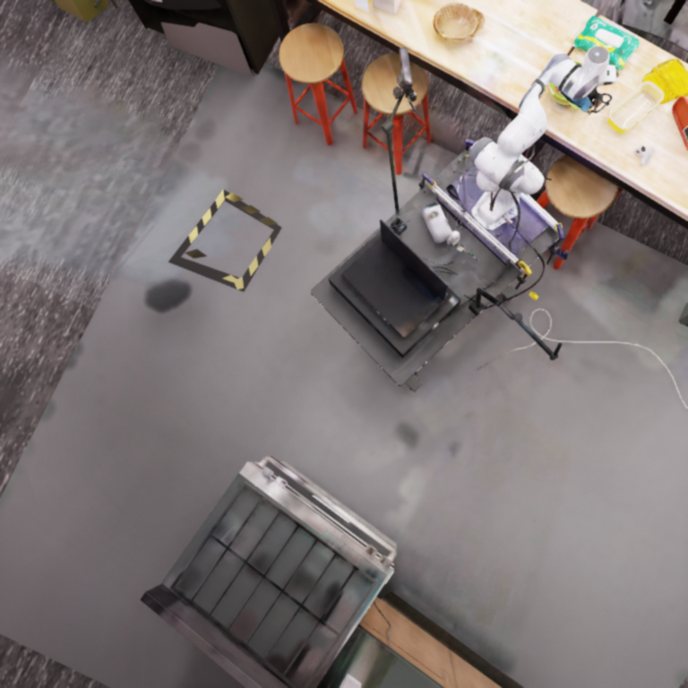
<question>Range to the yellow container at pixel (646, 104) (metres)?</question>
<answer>2.77</answer>
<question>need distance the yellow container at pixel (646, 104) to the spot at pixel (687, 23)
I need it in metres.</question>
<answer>1.30</answer>
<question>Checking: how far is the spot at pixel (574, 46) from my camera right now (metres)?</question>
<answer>2.84</answer>
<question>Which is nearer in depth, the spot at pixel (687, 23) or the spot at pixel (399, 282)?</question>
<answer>spot at pixel (399, 282)</answer>
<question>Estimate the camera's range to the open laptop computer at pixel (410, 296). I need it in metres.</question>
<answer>2.78</answer>
